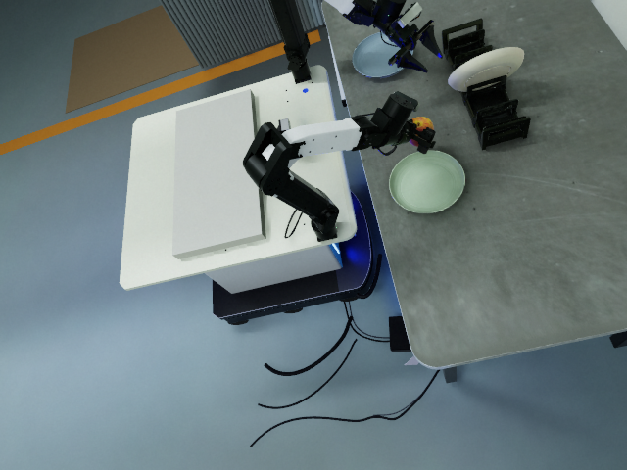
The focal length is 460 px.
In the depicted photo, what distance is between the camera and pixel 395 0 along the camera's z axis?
45.64 inches

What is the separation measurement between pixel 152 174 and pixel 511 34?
1.21 meters

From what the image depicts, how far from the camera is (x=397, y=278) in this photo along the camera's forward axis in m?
1.15

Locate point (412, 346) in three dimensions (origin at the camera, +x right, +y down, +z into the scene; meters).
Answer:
(0.231, 0.259, 1.070)

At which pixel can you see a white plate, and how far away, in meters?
(505,61), 1.149 meters

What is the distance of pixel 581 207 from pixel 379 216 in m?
0.48

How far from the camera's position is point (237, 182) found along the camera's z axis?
1.37 m

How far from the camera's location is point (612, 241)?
1.05 meters

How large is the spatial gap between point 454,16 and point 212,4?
1.51 meters

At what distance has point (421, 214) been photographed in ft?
3.96

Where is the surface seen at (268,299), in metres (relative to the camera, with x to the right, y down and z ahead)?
(-0.183, 0.264, 1.892)

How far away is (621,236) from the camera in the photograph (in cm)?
104.8

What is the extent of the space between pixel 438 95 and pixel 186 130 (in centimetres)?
80.9

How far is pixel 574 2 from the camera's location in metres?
1.37

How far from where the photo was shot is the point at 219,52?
9.056ft

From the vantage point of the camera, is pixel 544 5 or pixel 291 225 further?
pixel 544 5

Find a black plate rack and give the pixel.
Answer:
(495, 108)

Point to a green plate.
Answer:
(415, 172)

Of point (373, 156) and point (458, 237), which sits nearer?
point (458, 237)

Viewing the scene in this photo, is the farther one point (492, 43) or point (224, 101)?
point (224, 101)
